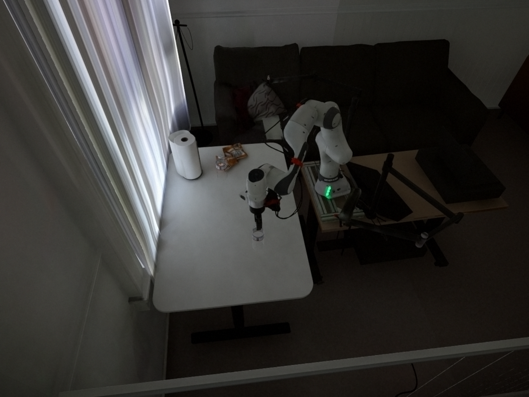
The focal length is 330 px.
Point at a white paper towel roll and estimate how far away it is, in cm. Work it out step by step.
Position in the image: (179, 153)
Opposite edges: (179, 130), (192, 179)
Apparent size = √((192 - 179)² + (179 - 130)²) = 51 px
Physical size ≈ 31.2 cm
Distance = focal length × physical size / apparent size = 330 × 31.2 / 51 = 201.9 cm
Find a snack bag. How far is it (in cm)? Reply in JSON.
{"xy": [236, 150], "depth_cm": 231.4}
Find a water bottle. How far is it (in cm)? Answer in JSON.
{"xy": [221, 165], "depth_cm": 206.0}
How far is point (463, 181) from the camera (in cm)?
203.7
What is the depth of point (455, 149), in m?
2.032
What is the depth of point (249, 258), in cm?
178.2
